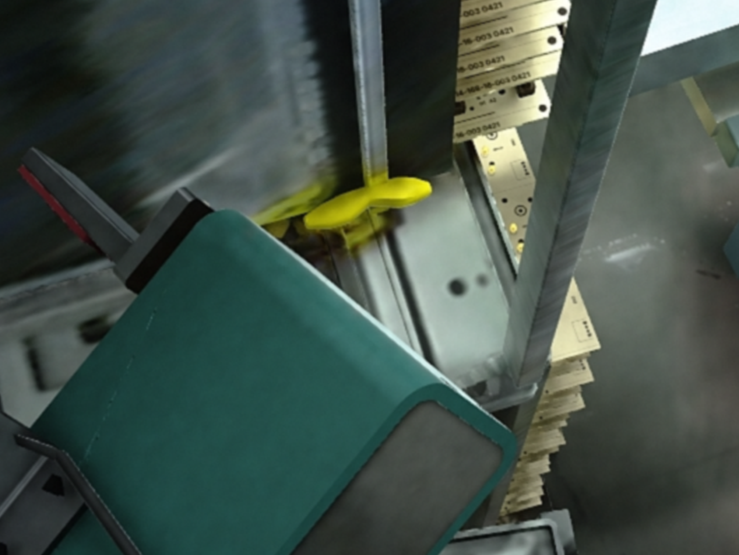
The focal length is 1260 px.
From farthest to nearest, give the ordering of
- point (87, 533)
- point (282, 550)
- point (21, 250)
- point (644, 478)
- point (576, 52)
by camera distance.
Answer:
point (644, 478)
point (21, 250)
point (576, 52)
point (87, 533)
point (282, 550)

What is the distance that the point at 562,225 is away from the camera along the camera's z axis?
399mm

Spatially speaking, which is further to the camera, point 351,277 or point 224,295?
point 351,277

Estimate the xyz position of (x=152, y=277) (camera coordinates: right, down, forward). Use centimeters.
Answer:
(-4.7, 0.0, 27.5)

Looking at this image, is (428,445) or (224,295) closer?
(428,445)

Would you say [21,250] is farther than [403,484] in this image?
Yes

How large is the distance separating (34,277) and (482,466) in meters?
0.360

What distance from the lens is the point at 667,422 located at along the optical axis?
130.6 cm

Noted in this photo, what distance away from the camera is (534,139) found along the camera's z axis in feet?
4.701

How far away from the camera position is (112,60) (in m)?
0.434

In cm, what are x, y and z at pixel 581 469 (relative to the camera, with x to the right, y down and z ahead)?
(21.5, 19.4, 129.1)

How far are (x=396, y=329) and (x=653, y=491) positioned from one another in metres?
0.778

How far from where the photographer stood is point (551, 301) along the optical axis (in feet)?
1.522

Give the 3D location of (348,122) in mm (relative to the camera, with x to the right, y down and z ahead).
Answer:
(-9, -64, 523)

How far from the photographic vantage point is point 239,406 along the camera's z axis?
247 millimetres

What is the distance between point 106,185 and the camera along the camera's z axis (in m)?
0.512

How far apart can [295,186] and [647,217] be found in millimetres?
897

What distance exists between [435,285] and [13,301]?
19.8 centimetres

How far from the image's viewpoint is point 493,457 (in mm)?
257

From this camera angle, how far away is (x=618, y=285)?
1.364 m

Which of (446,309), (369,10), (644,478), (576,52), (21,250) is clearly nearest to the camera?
(576,52)

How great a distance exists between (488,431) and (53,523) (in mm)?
90

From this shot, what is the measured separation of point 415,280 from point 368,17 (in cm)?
17.4
